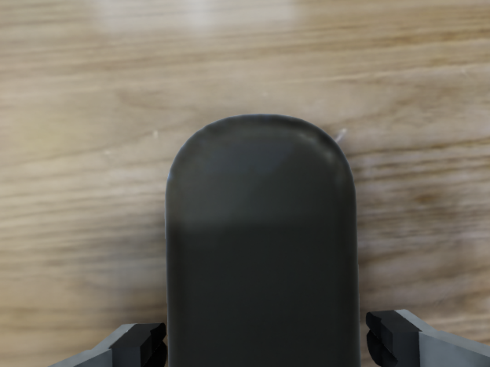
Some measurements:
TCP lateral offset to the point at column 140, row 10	Left 56 millimetres.
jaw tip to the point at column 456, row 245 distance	95 millimetres.
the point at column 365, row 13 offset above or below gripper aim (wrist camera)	Up 140 millimetres.
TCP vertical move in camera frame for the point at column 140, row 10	Up.
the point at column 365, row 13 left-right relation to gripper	Right.
